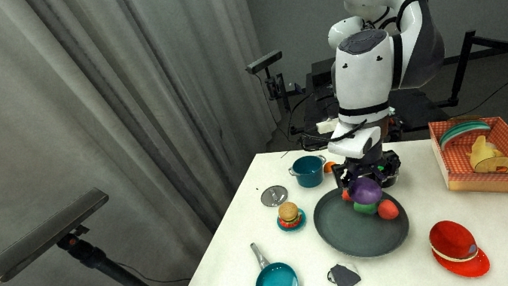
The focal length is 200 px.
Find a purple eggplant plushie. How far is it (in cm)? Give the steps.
Location: (367, 189)
Opposite edges: (365, 204), (368, 177)
Size in the image = √((368 − 365)² + (204 − 177)²) = 27 px
Real size ≈ 6.7 cm
Depth = focal length × real size ÷ size in the image = 200 × 6.7 ÷ 27 = 49.6 cm
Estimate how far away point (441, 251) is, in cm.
44.6
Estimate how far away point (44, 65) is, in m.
0.730
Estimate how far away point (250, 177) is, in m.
0.942
